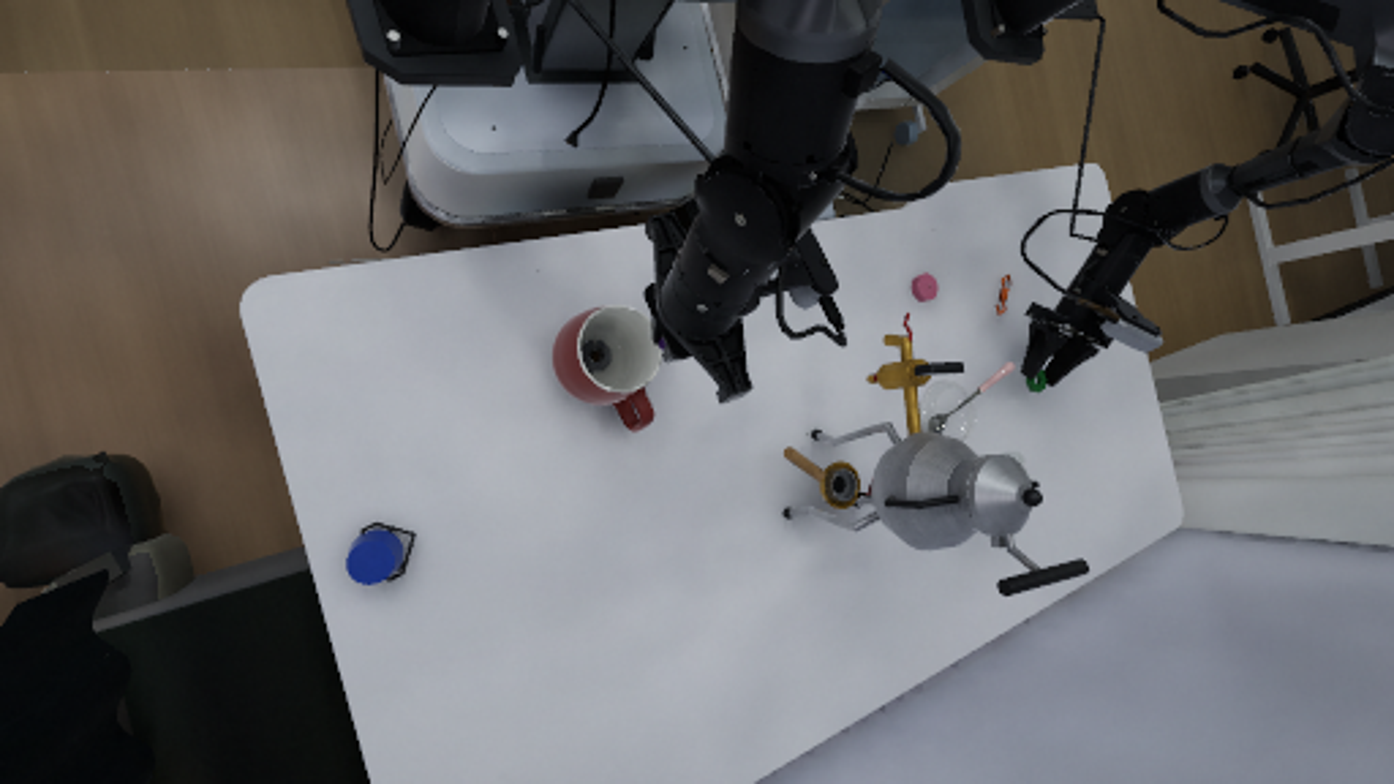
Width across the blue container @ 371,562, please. 5.2 cm
